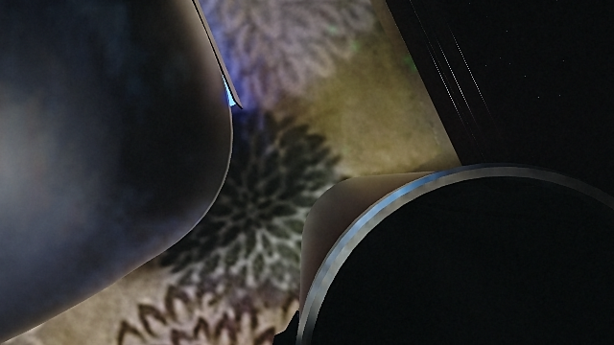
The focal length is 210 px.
Operator: the spot at pixel (225, 36) further than 30 cm from cam
Return a boolean.
Robot: true
Operator: the spot at pixel (256, 117) further than 18 cm from cam
Return a boolean.
Robot: true
Operator: the spot at pixel (464, 126) further than 19 cm from cam
Return a boolean.
Robot: true
Operator: the spot at pixel (248, 2) further than 21 cm from cam
Return a boolean.
Robot: true
Operator: the spot at pixel (72, 18) further than 5.8 cm from cam
Return a boolean.
Robot: true
Operator: the spot at pixel (60, 16) further than 30 cm from cam
Return a boolean.
Robot: false
Operator: What's the distance from my viewpoint to the spot at pixel (426, 236)?
Robot: 33.3 cm
Operator: what is distance between the spot at pixel (72, 18) and the spot at pixel (60, 16)
Robot: 0.5 cm
